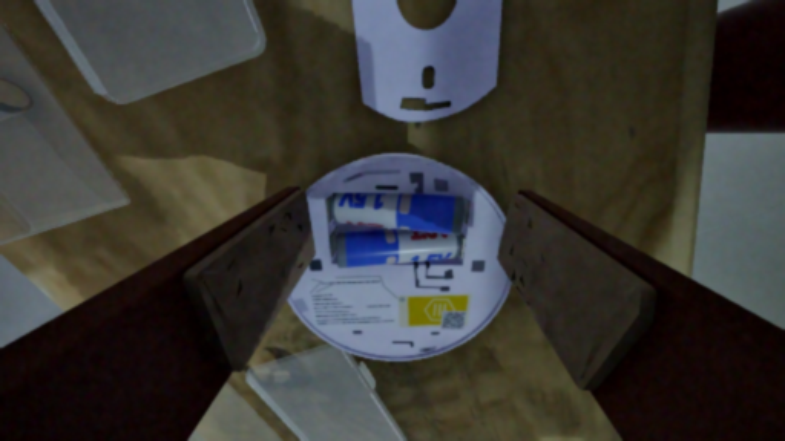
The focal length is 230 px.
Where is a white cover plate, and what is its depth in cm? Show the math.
Position in the image: (468, 69)
Edge pixels: (358, 61), (498, 61)
Apparent size = 498 - 358 = 140 px
True size: about 6.1 cm
Distance = focal length * true size / apparent size = 230 * 6.1 / 140 = 10.0 cm
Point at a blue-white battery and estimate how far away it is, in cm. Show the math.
Position in the image: (359, 245)
Edge pixels: (337, 250), (461, 241)
Apparent size = sqrt((461 - 337)^2 + (250 - 241)^2) = 124 px
True size: about 4.8 cm
Distance = focal length * true size / apparent size = 230 * 4.8 / 124 = 8.9 cm
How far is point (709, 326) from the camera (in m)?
0.024
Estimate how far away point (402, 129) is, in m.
0.110
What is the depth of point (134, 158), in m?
0.115
